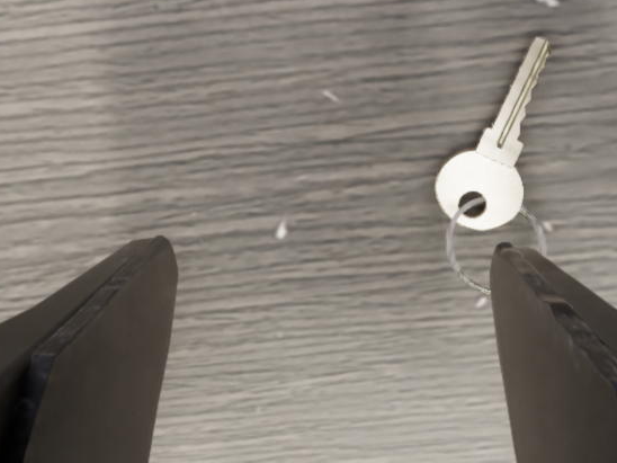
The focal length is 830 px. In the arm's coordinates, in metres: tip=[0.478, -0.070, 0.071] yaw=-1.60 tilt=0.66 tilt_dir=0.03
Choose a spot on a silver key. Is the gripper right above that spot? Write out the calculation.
Silver key: pixel (501, 145)
Going straight down, the gripper lands at: (346, 173)
Gap right in the image ≈ 0.034 m
Gap up in the image ≈ 0.007 m
Image right, in the arm's axes = (cos(yaw), sin(yaw)) = (cos(-1.60), sin(-1.60)) = (-0.029, -1.000)
Image up, in the arm's axes = (-sin(yaw), cos(yaw)) = (1.000, -0.029)
Move = gap right × image right + gap up × image up = 0.034 × (-0.029, -1.000) + 0.007 × (1.000, -0.029) = (0.006, -0.034) m
Goal = tip + move = (0.478, -0.070) + (0.006, -0.034) = (0.484, -0.104) m
Length of the move = √(0.006² + (-0.034)²) = 0.035 m
Lined up (within 0.02 m)? 0.035 ≥ 0.02, so no
